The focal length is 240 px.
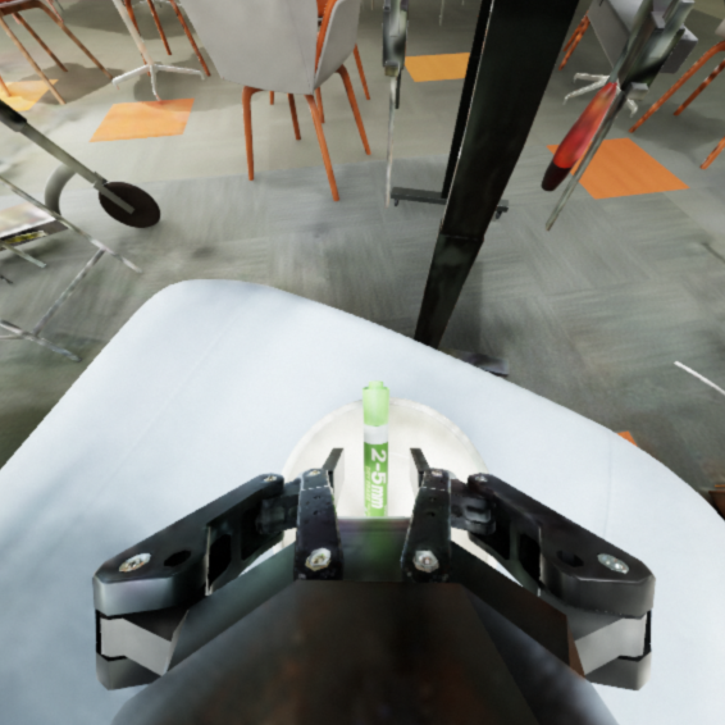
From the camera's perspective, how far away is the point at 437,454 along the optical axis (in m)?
0.17

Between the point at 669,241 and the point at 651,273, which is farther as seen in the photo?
the point at 669,241

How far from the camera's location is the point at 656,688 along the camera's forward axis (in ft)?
0.35

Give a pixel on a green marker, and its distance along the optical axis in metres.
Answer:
(374, 448), 0.148 metres

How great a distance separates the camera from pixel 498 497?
0.09m

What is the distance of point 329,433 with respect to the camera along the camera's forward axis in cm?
17.2

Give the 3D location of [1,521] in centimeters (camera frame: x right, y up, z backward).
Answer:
(-25.0, -11.4, -18.3)

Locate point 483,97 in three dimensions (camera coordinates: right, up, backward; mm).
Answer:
(149, 315, -300)

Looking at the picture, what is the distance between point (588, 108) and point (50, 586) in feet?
2.12

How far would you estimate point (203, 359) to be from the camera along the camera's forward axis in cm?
24.0

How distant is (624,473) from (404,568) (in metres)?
0.22

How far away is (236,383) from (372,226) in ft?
4.34

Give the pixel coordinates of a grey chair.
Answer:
(261,12)

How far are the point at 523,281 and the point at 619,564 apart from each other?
1305mm

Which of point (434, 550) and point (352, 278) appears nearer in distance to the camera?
point (434, 550)

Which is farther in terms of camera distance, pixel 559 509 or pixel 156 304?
pixel 156 304

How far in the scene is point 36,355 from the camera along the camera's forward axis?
105.7cm

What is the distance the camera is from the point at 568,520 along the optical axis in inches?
2.75

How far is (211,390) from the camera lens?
23.4 cm
